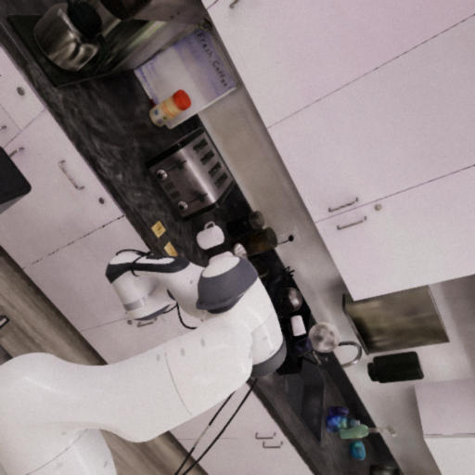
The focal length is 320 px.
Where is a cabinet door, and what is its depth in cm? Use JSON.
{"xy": [425, 140], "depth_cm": 100.5}
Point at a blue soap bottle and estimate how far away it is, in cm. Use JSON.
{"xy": [343, 424], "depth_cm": 176.4}
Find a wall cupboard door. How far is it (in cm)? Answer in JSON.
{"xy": [435, 214], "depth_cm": 110.6}
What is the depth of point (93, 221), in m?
1.195
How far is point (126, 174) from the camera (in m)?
1.129
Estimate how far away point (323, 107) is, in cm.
103.9
